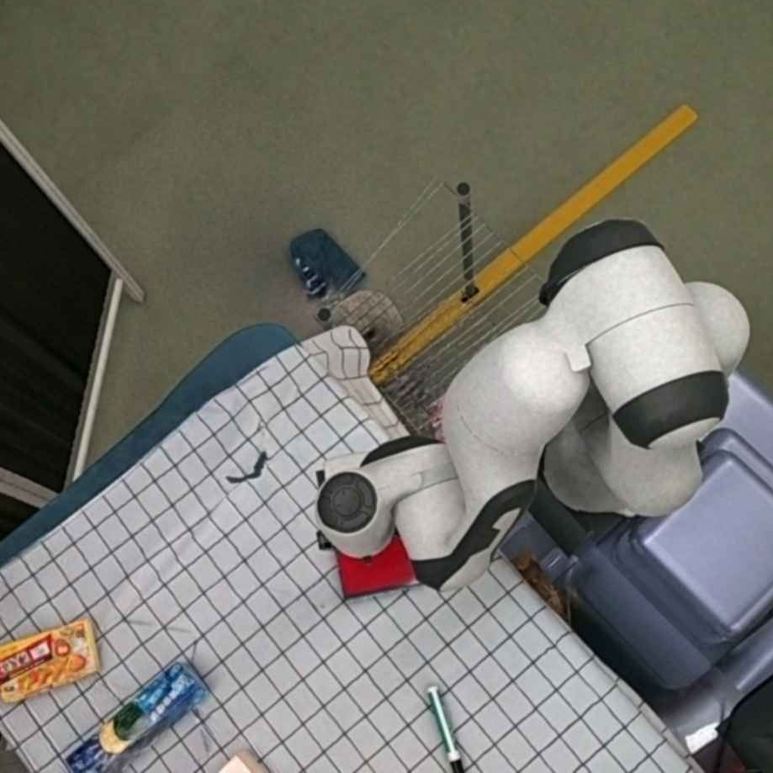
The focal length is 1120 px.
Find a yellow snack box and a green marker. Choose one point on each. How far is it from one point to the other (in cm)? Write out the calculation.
Yellow snack box: pixel (60, 661), depth: about 164.1 cm
Green marker: pixel (448, 735), depth: about 156.3 cm
Offset across the image: about 56.6 cm
Depth offset = 164.1 - 156.3 = 7.8 cm
Total distance = sqrt(offset across the image^2 + depth offset^2) = sqrt(56.6^2 + 7.8^2) = 57.1 cm
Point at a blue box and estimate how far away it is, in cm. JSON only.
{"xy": [170, 700], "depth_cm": 157.7}
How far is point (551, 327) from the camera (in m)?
1.031
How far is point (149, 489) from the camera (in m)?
1.724
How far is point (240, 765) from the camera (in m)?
1.555
